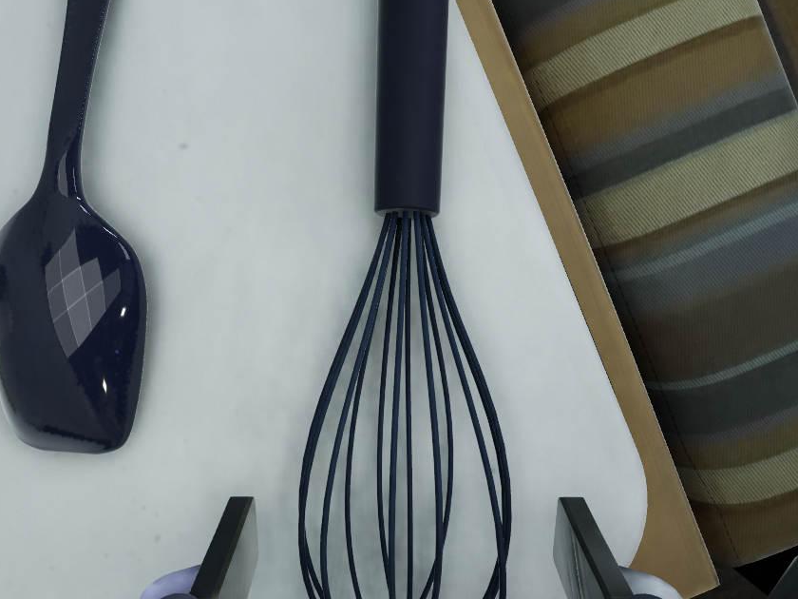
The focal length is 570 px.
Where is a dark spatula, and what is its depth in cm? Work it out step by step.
Location: (84, 345)
Endpoints: (64, 27), (64, 452)
Span in pixels = 452 - 27 = 425 px
True span: about 13.9 cm
Depth = focal length * true span / span in pixels = 570 * 13.9 / 425 = 18.6 cm
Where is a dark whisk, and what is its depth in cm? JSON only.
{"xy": [425, 55], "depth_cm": 17.2}
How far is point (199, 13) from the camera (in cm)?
19.7
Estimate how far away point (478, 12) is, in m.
0.23
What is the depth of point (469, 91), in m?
0.20
